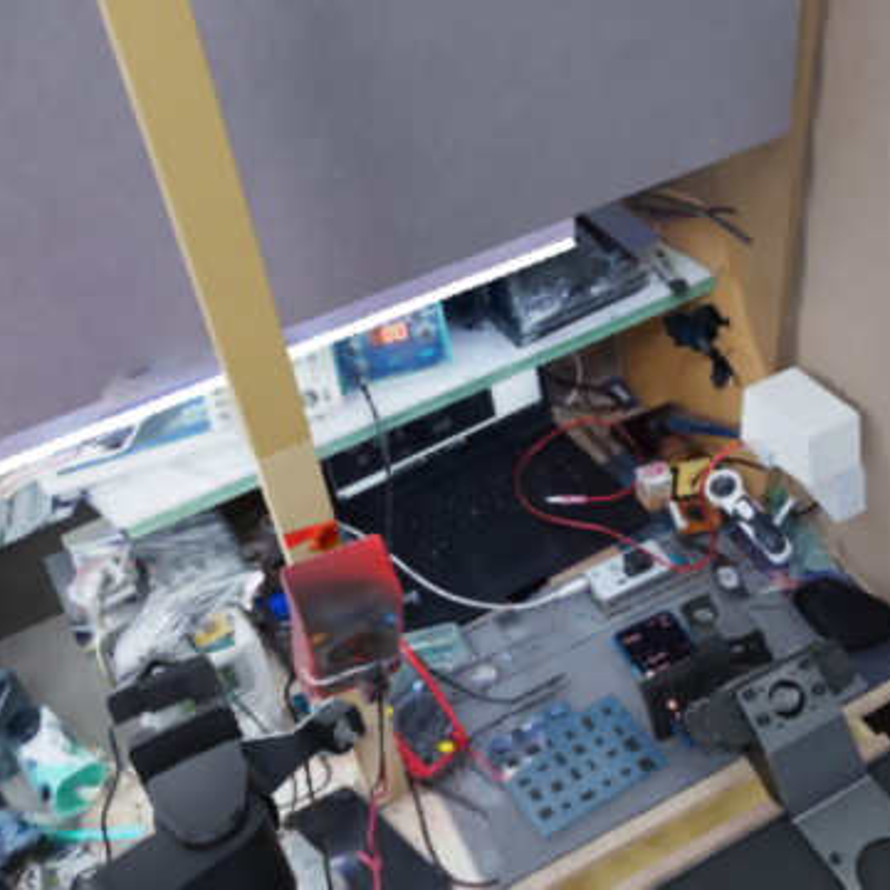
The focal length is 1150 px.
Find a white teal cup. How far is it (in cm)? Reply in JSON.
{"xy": [77, 775], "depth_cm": 125.5}
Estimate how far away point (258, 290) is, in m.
0.748
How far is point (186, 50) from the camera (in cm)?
63.4
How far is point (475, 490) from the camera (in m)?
1.492
